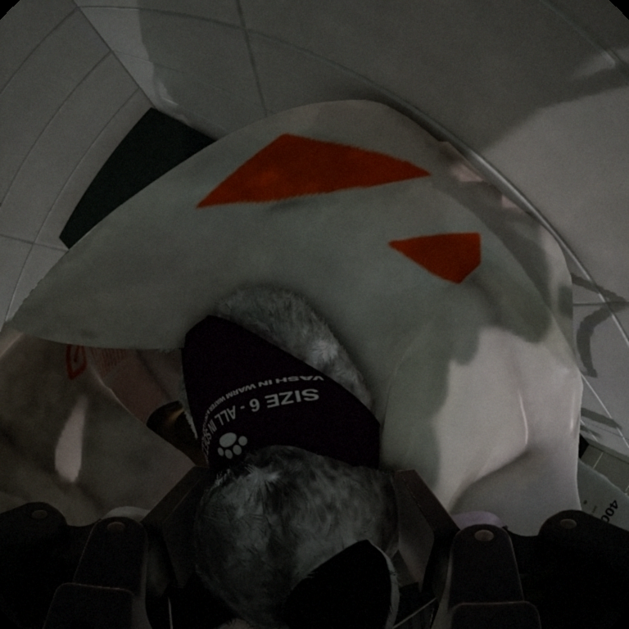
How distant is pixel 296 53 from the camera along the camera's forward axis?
101 mm

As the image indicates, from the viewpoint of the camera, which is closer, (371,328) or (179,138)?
(371,328)

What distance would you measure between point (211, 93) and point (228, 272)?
189 millimetres

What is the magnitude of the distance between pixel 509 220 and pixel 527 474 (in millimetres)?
111

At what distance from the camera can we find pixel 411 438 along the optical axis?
9.0cm

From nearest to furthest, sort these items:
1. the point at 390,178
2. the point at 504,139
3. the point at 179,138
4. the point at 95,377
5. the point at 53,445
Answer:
the point at 504,139, the point at 390,178, the point at 53,445, the point at 95,377, the point at 179,138

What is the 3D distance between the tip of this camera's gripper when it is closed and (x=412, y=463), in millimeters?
38

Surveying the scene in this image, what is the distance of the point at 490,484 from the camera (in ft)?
0.308

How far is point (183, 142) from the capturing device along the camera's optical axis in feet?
0.912

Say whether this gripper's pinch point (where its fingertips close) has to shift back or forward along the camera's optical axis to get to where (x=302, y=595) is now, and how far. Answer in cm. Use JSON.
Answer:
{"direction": "back", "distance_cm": 4.5}

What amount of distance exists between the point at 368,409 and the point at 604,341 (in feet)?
0.529

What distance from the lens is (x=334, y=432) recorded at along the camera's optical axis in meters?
0.083

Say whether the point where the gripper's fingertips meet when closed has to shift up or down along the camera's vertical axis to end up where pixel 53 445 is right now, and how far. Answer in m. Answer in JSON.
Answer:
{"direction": "down", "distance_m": 0.031}

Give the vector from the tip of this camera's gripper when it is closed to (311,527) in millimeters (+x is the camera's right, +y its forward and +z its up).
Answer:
(3, -32, 12)

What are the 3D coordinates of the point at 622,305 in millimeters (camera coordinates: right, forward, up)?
(148, 88, 5)

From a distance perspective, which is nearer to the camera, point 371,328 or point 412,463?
point 412,463

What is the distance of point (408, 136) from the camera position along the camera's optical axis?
0.103 metres

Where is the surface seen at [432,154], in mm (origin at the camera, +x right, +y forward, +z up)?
(50, 106, 67)

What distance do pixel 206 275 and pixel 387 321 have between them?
69mm

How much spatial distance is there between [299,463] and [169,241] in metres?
0.081

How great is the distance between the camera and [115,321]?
0.291 feet

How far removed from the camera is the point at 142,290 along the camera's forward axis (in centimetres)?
9.1

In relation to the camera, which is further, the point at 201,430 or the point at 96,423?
the point at 96,423

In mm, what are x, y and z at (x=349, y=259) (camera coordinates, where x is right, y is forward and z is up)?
(13, 112, 21)

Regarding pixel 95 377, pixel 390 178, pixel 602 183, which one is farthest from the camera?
pixel 95 377

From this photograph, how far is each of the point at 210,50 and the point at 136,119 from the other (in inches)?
9.46

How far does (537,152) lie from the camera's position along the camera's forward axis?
7.3 centimetres
